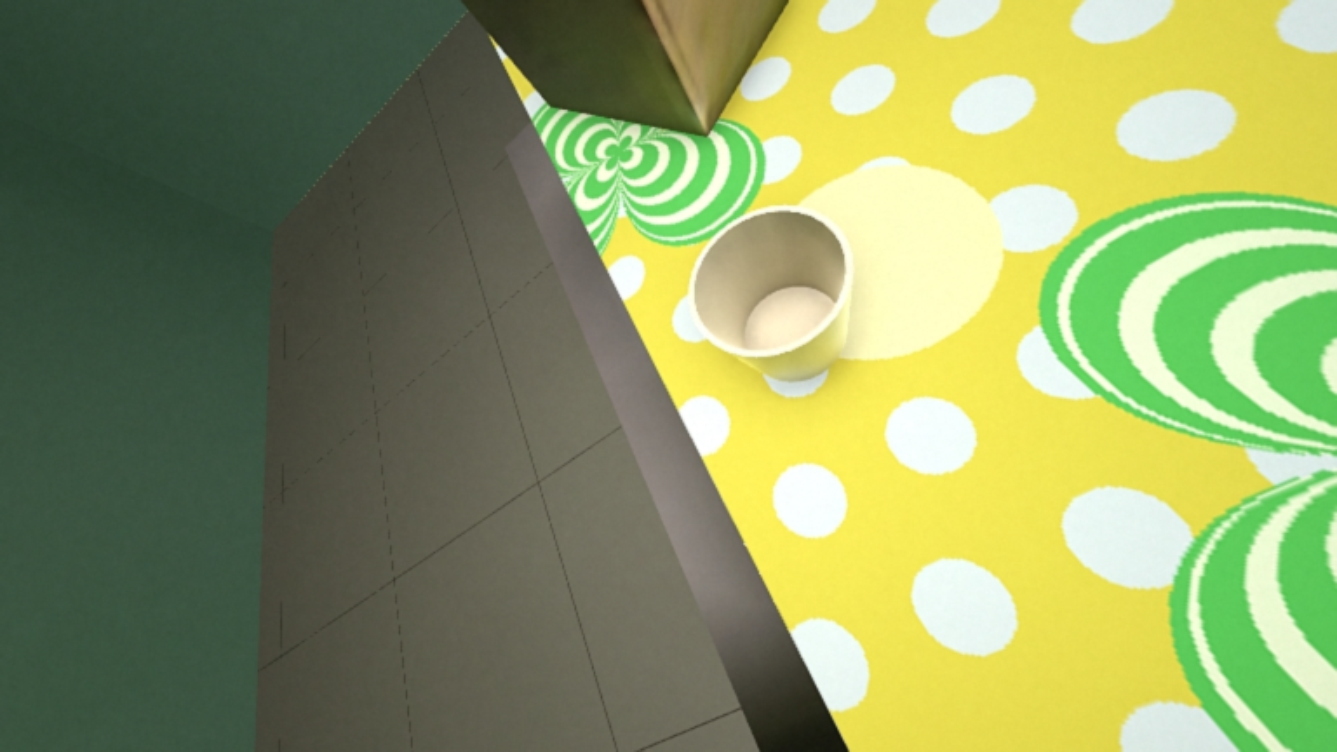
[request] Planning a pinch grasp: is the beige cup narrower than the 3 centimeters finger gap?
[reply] no
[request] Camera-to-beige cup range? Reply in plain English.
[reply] Maybe 16.5 centimeters.
